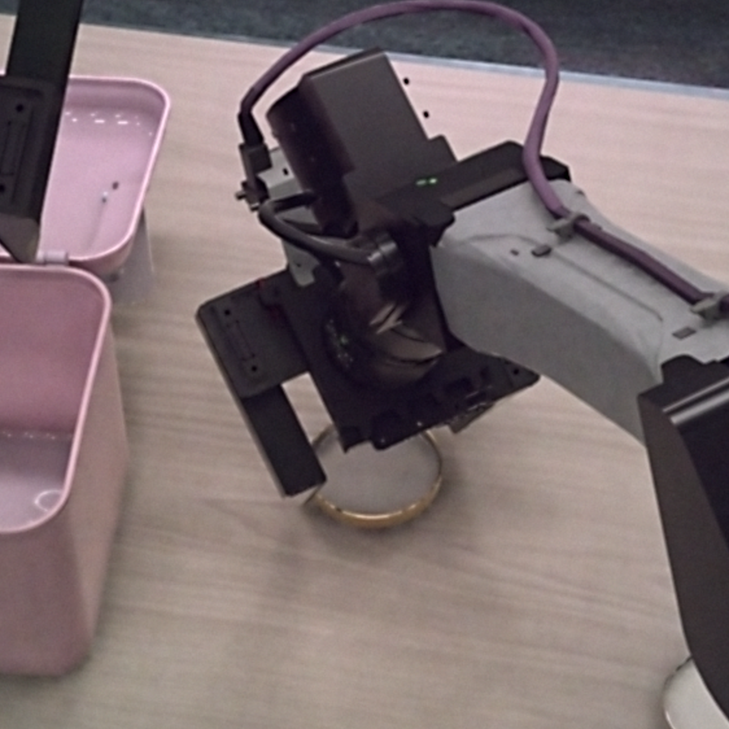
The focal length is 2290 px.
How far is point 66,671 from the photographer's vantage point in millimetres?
1104

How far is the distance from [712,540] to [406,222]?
224 mm

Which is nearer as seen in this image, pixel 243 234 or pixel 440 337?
pixel 440 337

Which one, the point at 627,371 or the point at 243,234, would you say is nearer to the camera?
the point at 627,371

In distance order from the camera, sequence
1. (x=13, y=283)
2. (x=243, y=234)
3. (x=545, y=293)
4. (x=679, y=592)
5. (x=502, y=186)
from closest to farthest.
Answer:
(x=679, y=592), (x=545, y=293), (x=502, y=186), (x=13, y=283), (x=243, y=234)

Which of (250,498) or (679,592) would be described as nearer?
(679,592)

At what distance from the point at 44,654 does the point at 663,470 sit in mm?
443

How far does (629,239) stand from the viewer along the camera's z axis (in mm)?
834

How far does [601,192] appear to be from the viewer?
4.268ft

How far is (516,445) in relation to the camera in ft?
3.889

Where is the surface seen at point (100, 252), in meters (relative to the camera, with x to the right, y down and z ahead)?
(-0.131, -0.056, 1.137)

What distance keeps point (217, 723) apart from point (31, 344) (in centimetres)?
21.3

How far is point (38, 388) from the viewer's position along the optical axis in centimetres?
116.7

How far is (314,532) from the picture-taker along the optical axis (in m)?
1.153

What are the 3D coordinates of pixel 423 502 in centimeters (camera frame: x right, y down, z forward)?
(3.0, 7.0, 115.3)

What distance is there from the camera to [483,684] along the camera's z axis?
109.3 centimetres

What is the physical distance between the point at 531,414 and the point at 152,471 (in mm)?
200

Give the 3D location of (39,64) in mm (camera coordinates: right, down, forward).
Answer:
(-116, -108, 819)

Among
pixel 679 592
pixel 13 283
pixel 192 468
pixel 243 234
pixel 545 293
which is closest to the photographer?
pixel 679 592

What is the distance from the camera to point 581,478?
117.1 centimetres

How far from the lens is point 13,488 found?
117.2cm

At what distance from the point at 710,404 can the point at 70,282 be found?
468 millimetres

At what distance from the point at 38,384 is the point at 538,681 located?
29.6cm
